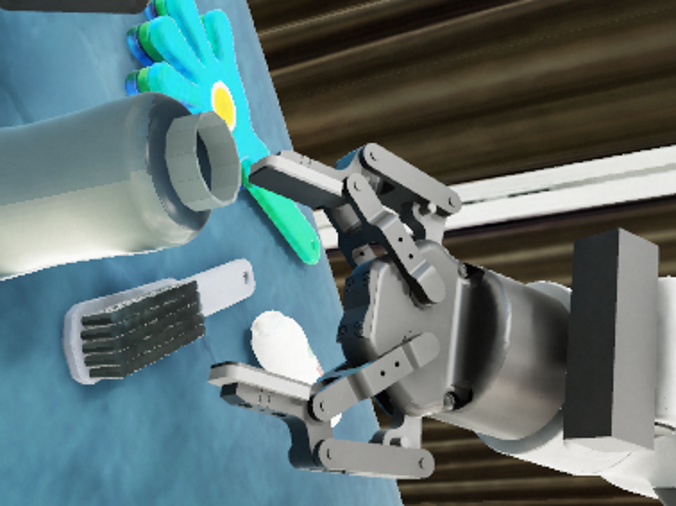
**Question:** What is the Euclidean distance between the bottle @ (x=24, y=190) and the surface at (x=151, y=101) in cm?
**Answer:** 5.7

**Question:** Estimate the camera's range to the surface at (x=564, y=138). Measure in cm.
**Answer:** 108.0

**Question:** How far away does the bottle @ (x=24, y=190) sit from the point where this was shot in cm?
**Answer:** 32.4

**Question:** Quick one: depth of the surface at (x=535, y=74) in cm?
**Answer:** 101.2

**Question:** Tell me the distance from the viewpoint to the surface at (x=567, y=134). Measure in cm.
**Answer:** 107.4

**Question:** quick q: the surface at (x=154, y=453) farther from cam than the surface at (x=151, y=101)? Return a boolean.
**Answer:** True

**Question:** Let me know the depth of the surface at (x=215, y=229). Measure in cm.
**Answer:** 59.2

